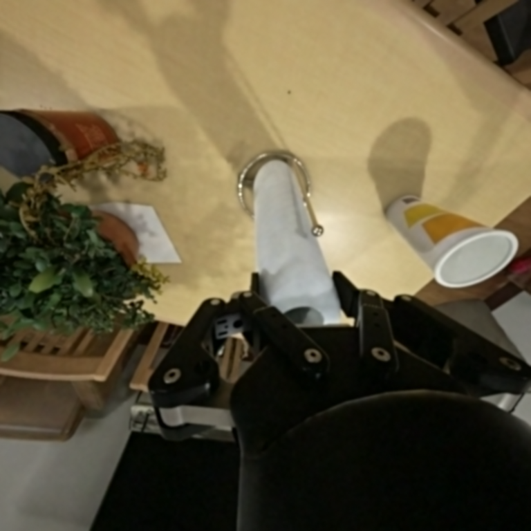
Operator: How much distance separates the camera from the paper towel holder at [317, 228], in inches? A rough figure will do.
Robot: 6 in
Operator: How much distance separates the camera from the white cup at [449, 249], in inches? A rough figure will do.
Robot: 10 in
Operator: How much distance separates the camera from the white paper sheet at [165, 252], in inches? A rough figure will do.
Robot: 18 in
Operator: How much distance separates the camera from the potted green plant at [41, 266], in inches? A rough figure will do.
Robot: 8 in
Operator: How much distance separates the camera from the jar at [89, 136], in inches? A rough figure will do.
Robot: 11 in
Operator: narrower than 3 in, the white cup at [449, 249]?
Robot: no
